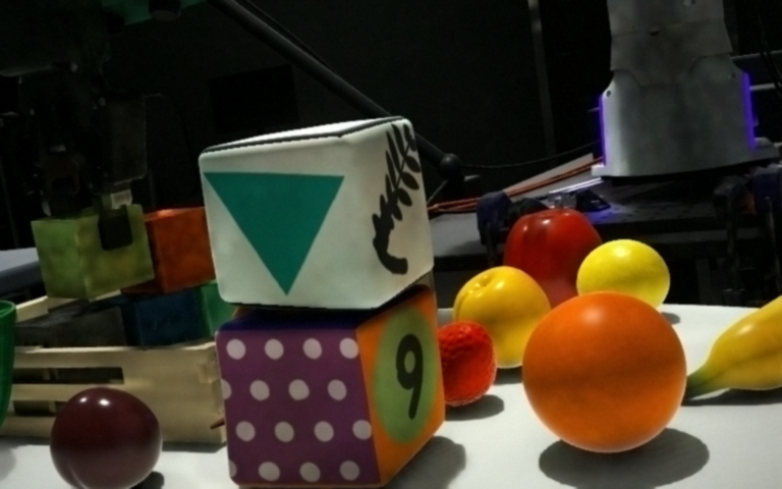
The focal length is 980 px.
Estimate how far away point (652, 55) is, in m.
0.948
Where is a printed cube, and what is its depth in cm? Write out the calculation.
Pixel: (314, 247)
Edges: (208, 237), (426, 206)
Size in the image = √((426 − 208)² + (237 − 206)²) = 220 px
Real size ≈ 10.3 cm
Distance = focal length × real size / size in the image = 980 × 10.3 / 220 = 45.9 cm
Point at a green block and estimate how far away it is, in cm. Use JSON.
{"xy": [79, 256], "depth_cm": 64.0}
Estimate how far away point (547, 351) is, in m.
0.417
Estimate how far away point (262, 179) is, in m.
0.422
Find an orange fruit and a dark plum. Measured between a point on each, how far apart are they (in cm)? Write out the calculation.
Orange fruit: pixel (621, 362), depth ≈ 40.2 cm
Dark plum: pixel (109, 423), depth ≈ 46.1 cm
Gap in the image plane ≈ 22.9 cm
Depth gap = 46.1 − 40.2 = 5.9 cm
Total distance = √(gap in the image plane² + depth gap²) = √(22.9² + 5.9²) = 23.6 cm
